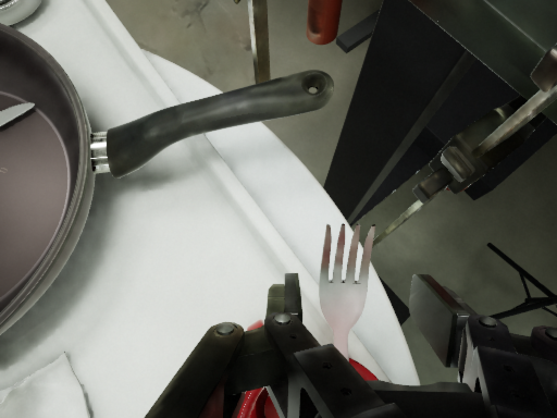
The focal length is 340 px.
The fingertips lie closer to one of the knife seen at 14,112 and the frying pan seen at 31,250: the frying pan.
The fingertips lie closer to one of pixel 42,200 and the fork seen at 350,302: the fork seen at 350,302.
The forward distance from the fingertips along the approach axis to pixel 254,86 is eleven centimetres.
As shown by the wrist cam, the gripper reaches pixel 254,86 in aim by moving up.
